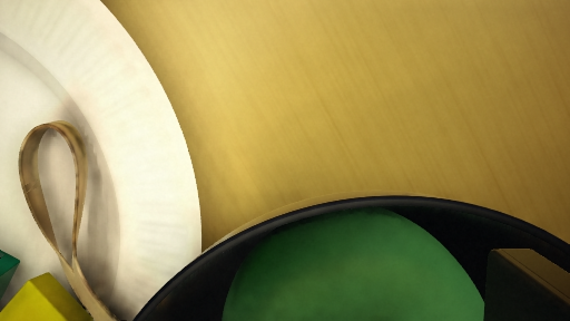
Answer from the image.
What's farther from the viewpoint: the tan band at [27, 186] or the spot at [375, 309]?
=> Measured from the camera, the farther of the tan band at [27, 186] and the spot at [375, 309] is the tan band at [27, 186].
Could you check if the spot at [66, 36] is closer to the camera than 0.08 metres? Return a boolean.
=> false
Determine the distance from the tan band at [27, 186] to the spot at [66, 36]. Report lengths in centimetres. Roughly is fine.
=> Measured in 3D, the distance from the tan band at [27, 186] to the spot at [66, 36] is 6 centimetres.
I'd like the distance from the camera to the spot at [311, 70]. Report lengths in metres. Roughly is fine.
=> Measured from the camera, the spot at [311, 70] is 0.18 metres away.
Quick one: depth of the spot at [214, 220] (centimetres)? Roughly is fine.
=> The distance between the lens and the spot at [214, 220] is 19 centimetres.
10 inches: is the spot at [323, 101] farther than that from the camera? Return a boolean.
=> false
